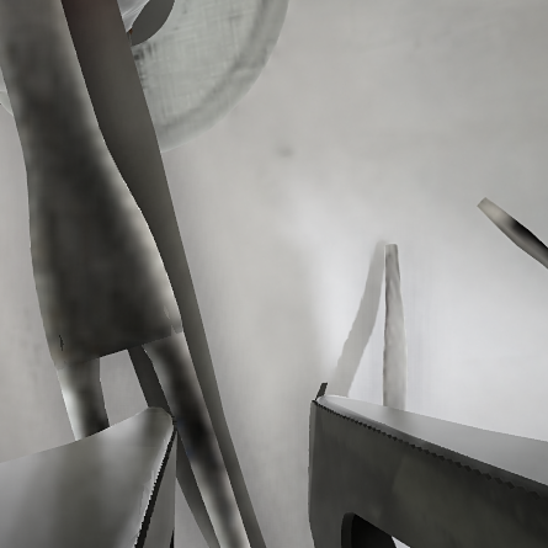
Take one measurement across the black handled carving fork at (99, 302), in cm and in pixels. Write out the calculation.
Real size ≈ 1.8 cm
Opposite edges: (42, 320), (169, 281)
Size in pixels = √((169 − 42)² + (320 − 281)²) = 133 px
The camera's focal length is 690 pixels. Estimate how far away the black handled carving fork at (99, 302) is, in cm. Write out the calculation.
Distance from the camera = focal length × real size / size in pixels = 690 × 1.8 / 133 = 9.3 cm
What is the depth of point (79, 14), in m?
0.10
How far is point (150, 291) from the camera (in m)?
0.09
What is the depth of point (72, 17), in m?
0.10
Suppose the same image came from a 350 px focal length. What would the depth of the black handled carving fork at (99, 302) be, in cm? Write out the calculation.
Distance from the camera = focal length × real size / size in pixels = 350 × 1.8 / 133 = 4.7 cm
